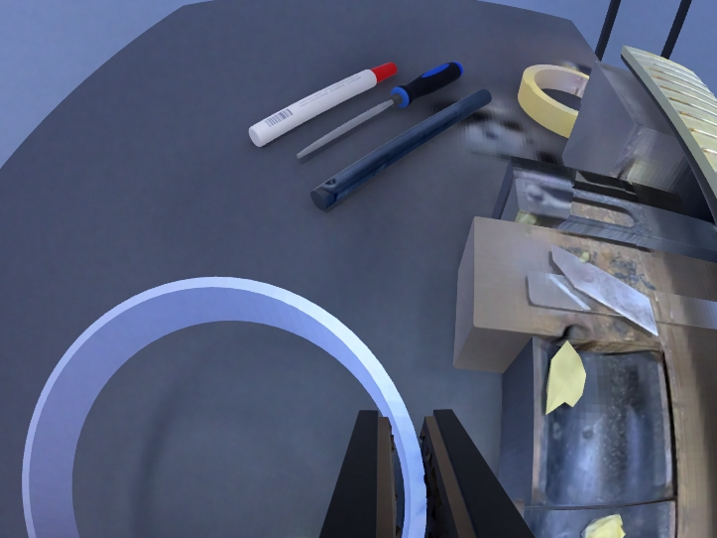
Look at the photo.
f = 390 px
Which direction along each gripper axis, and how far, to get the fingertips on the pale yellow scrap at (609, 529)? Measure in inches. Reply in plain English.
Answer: The fingertips will meet the pale yellow scrap at (609, 529) after a gripper-frame move of 3.0in to the right, 1.9in down and 0.9in forward.
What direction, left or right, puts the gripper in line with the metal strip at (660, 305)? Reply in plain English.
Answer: To center on the metal strip at (660, 305), the arm must translate right.
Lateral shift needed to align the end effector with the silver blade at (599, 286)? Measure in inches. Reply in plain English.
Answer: Seen from the wrist camera, the silver blade at (599, 286) is offset from the fingertips by 3.4in to the right.
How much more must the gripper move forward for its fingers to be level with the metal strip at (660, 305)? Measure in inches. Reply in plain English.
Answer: The along-axis distance from the fingertips to the metal strip at (660, 305) works out to 2.6in.
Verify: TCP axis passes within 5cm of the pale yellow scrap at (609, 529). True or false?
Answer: false
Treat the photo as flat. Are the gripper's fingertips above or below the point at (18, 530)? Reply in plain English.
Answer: The gripper's fingertips appear above the point at (18, 530) in the photo.
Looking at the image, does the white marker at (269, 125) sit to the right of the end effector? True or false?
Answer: false
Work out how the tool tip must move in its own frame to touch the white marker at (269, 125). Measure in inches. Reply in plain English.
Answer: Measured from the fingertips in the gripper's frame, the white marker at (269, 125) lies 3.3in to the left, 5.6in up and 7.2in forward.
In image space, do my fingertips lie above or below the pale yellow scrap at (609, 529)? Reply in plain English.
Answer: In the photo, the fingertips are above the pale yellow scrap at (609, 529).
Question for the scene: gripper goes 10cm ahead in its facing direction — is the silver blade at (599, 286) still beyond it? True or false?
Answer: false
